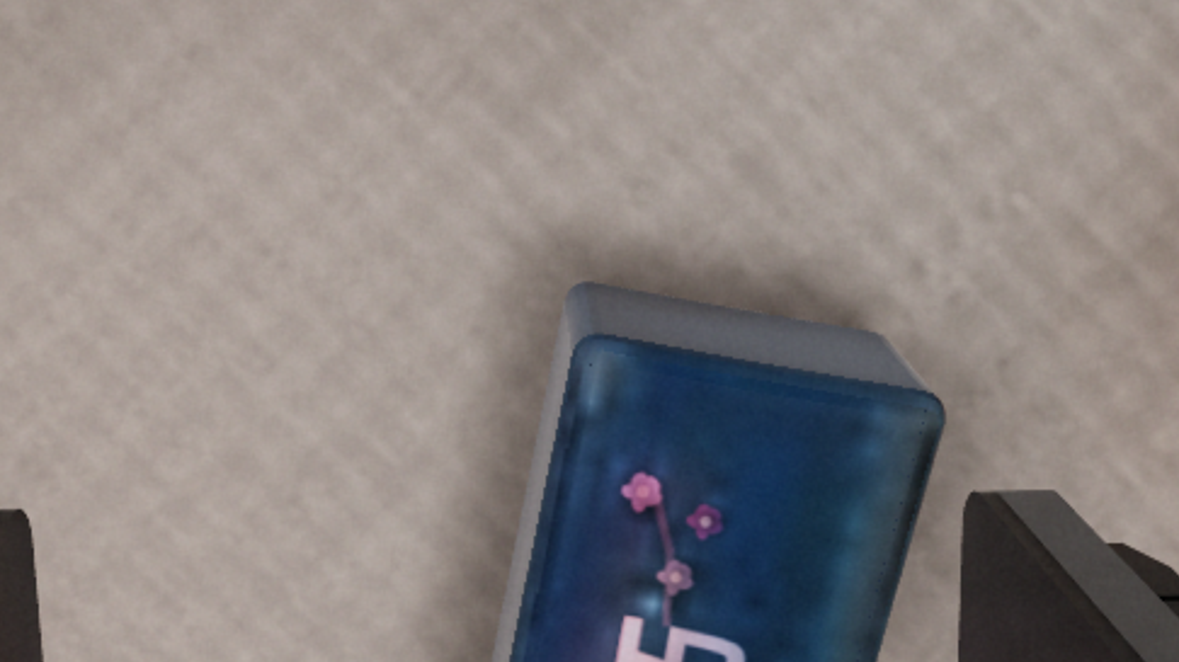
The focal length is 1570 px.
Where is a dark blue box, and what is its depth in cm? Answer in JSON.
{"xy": [765, 546], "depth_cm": 23.6}
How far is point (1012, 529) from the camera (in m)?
0.129
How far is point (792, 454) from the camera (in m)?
0.233
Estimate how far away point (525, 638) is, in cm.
24.3
